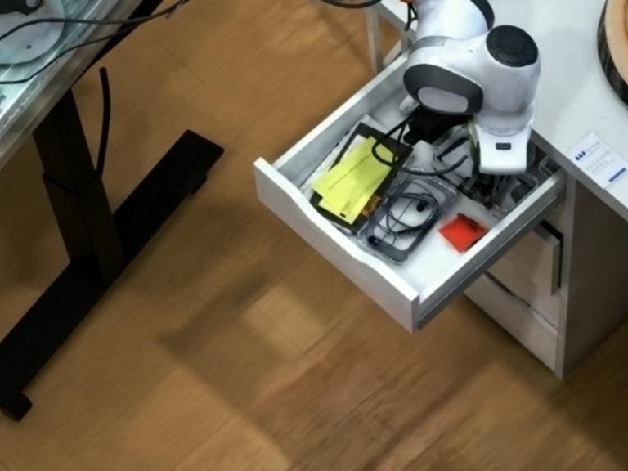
State how much farther from the camera the point at x=111, y=387 is than the dark grey folder at pixel x=358, y=133.
A: 0.23 m
B: 0.51 m
C: 0.34 m
B: 0.51 m
Check the photo: how much farther is the point at x=161, y=195 than the cleaning wipes packet at pixel x=594, y=159?
A: 0.37 m
B: 1.64 m
C: 0.17 m
D: 0.77 m
D: 0.77 m
distance from camera to the flat yellow paper at pixel x=361, y=169?
A: 3.06 m
B: 1.45 m
A: 3.06 m
Tell me the distance between the camera and the point at x=171, y=380.
A: 3.61 m
B: 13.74 m
C: 7.04 m
A: 3.61 m
Looking at this photo, what's the depth of the earphones at pixel x=422, y=205?
A: 3.04 m
B: 5.69 m
C: 10.67 m
A: 3.04 m
I want the one farther from the camera, the point at x=13, y=54 or the point at x=51, y=317.
A: the point at x=13, y=54
B: the point at x=51, y=317
B: the point at x=51, y=317
The point at x=62, y=149 closer than 5.8 m to the lens?
A: No
B: Yes
B: Yes
How far from the camera would you say the point at x=11, y=331 is?
A: 3.56 m
B: 7.16 m
A: 3.56 m
